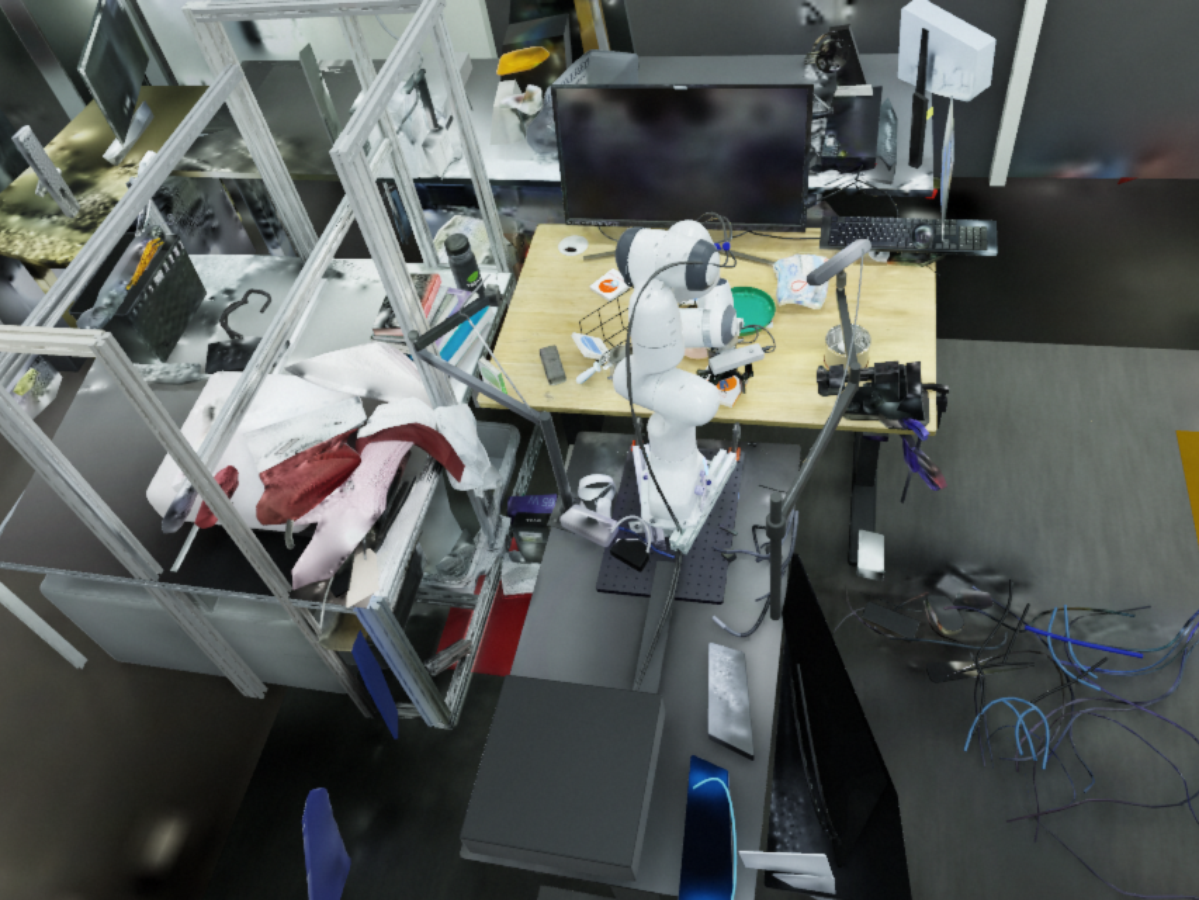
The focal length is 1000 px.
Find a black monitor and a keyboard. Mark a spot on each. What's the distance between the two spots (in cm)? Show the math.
Black monitor: at (699, 128), depth ≈ 279.7 cm
Keyboard: at (838, 232), depth ≈ 289.6 cm
Difference across the image ≈ 49.4 cm
Depth difference = 289.6 - 279.7 = 9.9 cm
Distance = √(difference across the image² + depth difference²) = √(49.4² + 9.9²) = 50.4 cm
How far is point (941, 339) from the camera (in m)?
3.67
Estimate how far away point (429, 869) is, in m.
2.76
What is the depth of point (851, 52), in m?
3.06
